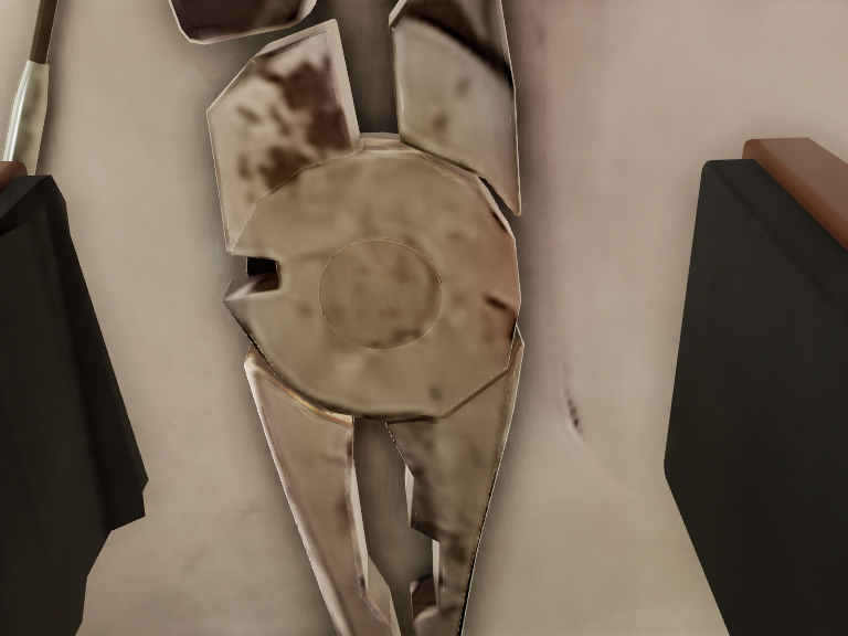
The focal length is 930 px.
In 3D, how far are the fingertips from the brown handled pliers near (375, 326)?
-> 1.9 centimetres
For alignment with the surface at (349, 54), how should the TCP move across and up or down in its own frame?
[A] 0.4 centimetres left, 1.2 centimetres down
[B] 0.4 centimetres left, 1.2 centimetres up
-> [B]
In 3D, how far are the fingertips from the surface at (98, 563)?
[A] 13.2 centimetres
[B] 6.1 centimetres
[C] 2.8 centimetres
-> [B]
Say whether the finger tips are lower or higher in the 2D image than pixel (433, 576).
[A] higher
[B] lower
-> [A]
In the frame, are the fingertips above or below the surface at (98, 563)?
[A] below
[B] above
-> [B]
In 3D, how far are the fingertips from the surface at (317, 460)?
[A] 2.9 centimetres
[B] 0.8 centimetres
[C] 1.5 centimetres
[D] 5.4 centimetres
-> [A]
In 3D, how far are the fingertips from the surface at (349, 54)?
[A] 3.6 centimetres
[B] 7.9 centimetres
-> [A]
